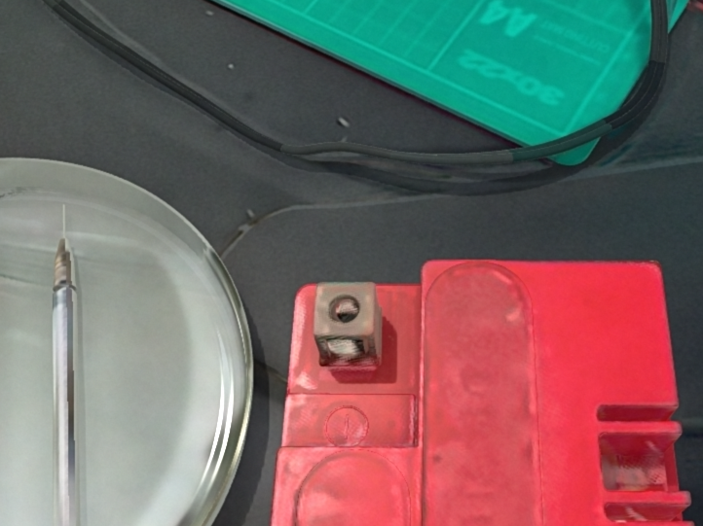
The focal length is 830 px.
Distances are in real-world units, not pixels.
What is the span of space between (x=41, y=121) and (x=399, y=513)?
0.698 feet

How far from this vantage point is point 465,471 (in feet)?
0.423

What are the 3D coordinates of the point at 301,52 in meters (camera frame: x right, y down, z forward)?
(-0.017, -0.072, 0.292)

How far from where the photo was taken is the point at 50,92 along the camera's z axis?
0.962 feet

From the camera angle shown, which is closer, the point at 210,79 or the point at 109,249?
the point at 109,249

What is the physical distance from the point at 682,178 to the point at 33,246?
7.89 inches

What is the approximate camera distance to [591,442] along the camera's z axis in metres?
0.130

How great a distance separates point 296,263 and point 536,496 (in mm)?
138

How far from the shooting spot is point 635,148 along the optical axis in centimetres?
26.0

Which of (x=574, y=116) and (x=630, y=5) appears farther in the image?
(x=630, y=5)

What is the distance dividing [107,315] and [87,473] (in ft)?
0.153

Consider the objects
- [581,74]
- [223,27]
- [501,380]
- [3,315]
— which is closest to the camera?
[501,380]

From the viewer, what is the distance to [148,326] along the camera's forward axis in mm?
243

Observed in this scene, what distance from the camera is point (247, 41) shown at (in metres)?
0.297

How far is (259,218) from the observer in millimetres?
260

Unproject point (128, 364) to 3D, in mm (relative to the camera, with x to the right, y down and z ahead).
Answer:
(-63, 29, 238)

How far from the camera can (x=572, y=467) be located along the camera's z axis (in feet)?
0.420
